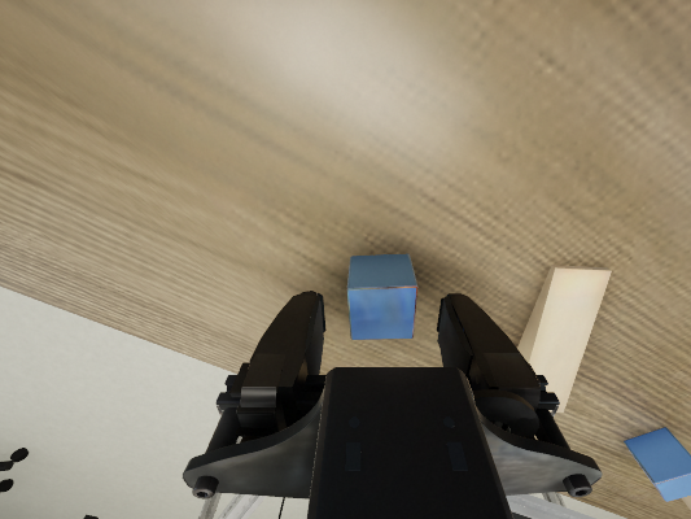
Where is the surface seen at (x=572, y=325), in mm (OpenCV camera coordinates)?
(120, 35, 155)

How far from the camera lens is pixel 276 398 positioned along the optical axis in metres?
0.09

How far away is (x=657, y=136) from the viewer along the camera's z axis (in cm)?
11.9

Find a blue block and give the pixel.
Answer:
(384, 282)

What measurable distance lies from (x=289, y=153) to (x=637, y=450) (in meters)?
0.30

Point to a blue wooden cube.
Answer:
(670, 476)

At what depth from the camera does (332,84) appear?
0.12 meters

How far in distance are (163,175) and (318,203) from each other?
0.07 m

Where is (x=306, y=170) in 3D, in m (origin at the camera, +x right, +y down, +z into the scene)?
(-0.016, -0.039, 0.136)

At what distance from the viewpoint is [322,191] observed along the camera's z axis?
0.14 meters

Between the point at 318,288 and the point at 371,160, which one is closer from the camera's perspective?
the point at 371,160

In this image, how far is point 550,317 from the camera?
0.15 m

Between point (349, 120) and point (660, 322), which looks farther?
point (660, 322)

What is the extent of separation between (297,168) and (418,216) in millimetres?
59

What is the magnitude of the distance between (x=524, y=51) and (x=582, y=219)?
79mm

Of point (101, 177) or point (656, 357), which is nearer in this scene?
point (101, 177)

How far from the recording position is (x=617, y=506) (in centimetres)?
26.0

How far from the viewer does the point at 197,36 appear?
0.12m

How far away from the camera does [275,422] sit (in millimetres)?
86
